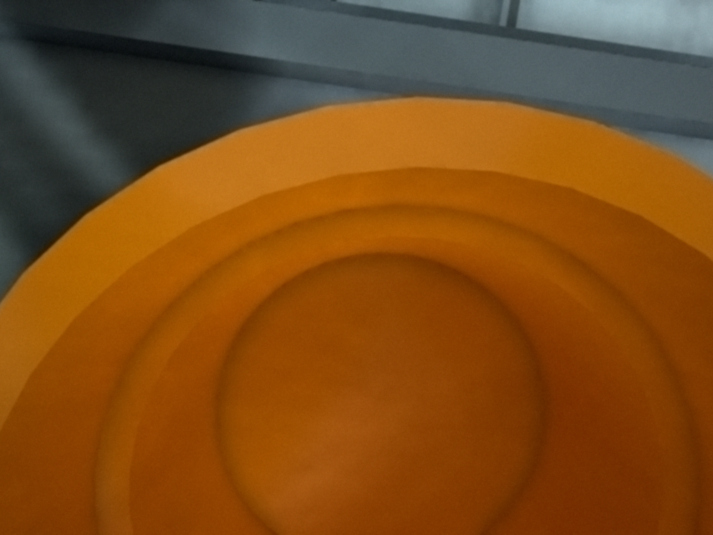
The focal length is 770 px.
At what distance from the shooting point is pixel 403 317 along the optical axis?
96 mm

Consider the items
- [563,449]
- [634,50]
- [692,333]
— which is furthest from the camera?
[634,50]

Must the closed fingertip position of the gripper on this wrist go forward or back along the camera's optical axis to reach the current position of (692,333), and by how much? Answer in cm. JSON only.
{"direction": "back", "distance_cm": 1.8}

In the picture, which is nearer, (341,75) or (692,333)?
(692,333)

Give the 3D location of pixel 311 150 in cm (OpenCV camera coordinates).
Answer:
(-0.3, -0.8, 5.1)

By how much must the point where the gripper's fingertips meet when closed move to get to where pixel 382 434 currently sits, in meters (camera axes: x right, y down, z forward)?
(0.000, 0.000, 0.015)

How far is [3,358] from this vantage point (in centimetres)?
5.2

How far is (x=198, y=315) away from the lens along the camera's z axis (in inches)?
2.81

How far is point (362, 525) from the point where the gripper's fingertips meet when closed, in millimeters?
22

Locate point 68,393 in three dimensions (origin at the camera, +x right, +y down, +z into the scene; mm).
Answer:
(-23, 10, 61)

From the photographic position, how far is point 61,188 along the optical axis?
115mm

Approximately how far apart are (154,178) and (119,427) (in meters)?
0.032

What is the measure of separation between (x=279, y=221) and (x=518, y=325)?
0.043 metres

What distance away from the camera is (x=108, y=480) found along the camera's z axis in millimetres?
73

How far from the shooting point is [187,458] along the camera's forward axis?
0.089m

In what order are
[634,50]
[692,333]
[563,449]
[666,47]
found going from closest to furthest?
[692,333]
[563,449]
[634,50]
[666,47]

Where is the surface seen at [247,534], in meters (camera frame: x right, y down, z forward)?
(-0.014, 0.033, 0.096)

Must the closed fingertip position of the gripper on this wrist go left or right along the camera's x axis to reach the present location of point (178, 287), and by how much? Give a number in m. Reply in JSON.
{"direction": "left", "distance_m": 0.019}

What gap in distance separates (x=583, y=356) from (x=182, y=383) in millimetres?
43

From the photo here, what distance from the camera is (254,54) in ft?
0.361

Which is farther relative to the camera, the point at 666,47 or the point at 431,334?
the point at 666,47

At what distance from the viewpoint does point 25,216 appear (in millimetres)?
115

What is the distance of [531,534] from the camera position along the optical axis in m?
0.095

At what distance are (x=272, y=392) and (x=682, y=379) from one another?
0.048 m

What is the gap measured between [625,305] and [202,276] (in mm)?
39

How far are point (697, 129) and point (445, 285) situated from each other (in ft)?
0.163
